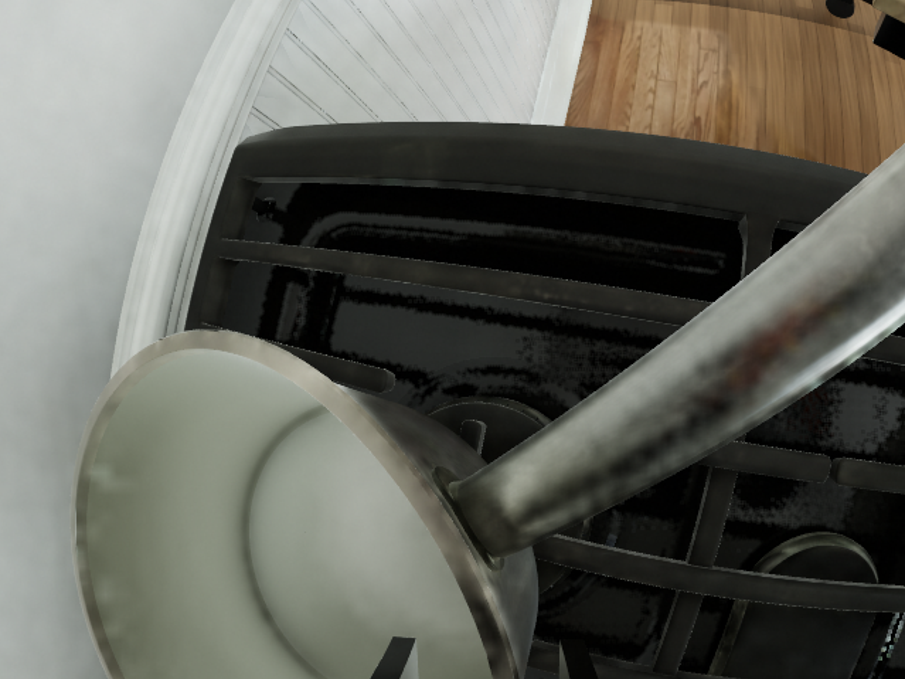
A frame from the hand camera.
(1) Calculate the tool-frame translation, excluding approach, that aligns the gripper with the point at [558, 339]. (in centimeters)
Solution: right by 3.3; up by 11.1
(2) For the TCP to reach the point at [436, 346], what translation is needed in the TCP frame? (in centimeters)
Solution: left by 3.3; up by 11.0; forward by 14.3
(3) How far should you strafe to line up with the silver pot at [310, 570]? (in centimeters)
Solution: left by 8.8
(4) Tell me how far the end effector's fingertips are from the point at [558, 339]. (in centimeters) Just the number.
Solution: 16.9
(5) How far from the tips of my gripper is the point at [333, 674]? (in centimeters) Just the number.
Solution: 13.5
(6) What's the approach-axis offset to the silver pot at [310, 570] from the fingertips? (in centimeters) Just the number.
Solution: 9.0
